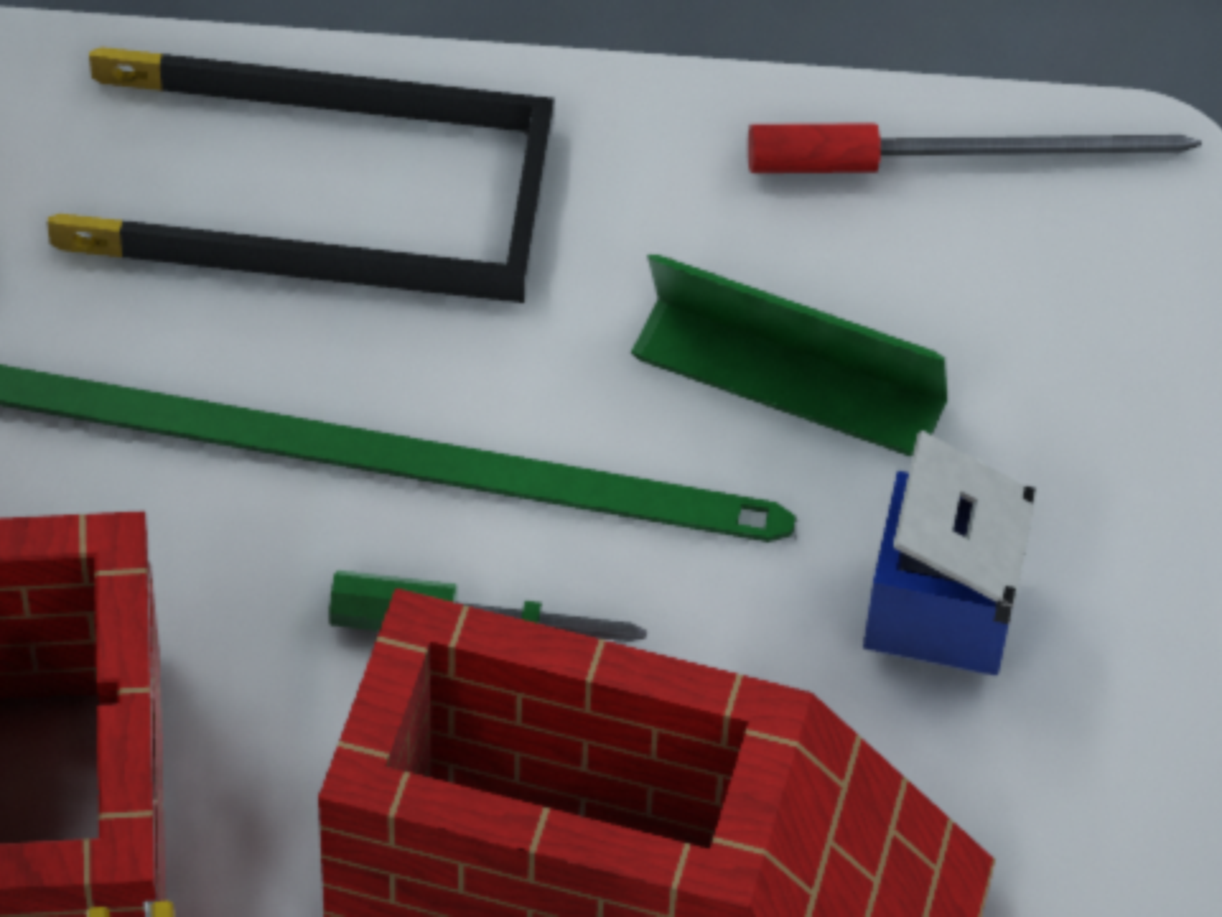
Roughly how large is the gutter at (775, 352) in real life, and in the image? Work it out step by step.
Physical span ~ 9.9 cm
Opposite edges: (652, 309), (941, 410)
Apparent span = sqrt((941 - 652)**2 + (410 - 309)**2) = 306 px
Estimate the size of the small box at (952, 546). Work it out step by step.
Physical span ~ 6.5 cm
Opposite edges: (928, 662), (972, 458)
Apparent span = sqrt((972 - 928)**2 + (662 - 458)**2) = 209 px
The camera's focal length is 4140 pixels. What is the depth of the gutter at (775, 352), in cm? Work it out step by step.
Depth = focal length * physical span / apparent span = 4140 * 9.9 / 306 = 133.9 cm
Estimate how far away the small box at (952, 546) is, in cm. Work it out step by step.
Depth = focal length * physical span / apparent span = 4140 * 6.5 / 209 = 128.8 cm
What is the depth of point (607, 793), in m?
1.205
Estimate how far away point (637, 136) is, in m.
1.379
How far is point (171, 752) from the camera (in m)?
1.232
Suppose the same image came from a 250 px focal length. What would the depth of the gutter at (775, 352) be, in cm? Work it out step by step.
Depth = focal length * physical span / apparent span = 250 * 9.9 / 306 = 8.1 cm
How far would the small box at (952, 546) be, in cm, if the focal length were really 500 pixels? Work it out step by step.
Depth = focal length * physical span / apparent span = 500 * 6.5 / 209 = 15.6 cm
